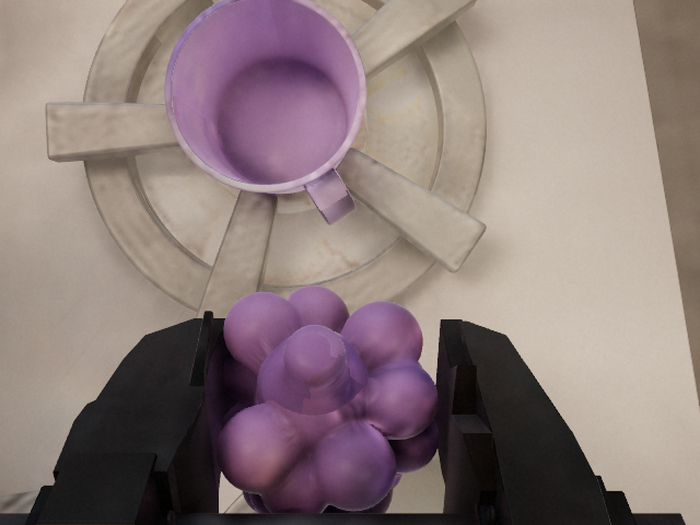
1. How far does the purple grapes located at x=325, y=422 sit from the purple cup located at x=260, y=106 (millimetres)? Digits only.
148
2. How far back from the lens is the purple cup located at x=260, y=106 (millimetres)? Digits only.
245
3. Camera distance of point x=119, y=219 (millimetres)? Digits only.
249
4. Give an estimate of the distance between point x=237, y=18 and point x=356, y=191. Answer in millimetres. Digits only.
61
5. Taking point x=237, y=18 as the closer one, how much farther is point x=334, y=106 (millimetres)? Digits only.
37
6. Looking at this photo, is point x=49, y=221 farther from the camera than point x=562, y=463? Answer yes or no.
Yes
